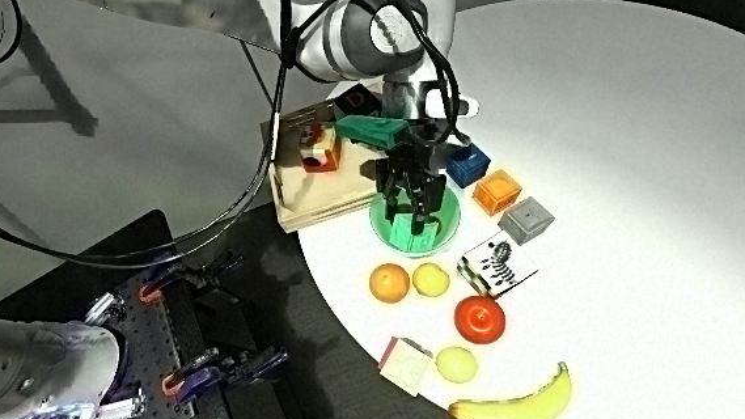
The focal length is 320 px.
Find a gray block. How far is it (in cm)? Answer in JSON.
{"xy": [520, 216], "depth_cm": 54.1}
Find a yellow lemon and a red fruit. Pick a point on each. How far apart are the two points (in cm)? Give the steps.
Yellow lemon: at (461, 359), depth ≈ 47.0 cm
Red fruit: at (483, 325), depth ≈ 46.5 cm
Offset in the image plane ≈ 5.9 cm
Depth offset = 47.0 − 46.5 = 0.5 cm
Distance = √(offset in the image plane² + depth offset²) = √(5.9² + 0.5²) = 5.9 cm
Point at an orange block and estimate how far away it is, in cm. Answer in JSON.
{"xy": [487, 189], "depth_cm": 57.6}
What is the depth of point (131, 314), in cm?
61.0
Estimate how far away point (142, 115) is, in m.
1.048
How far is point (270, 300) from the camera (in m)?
1.430
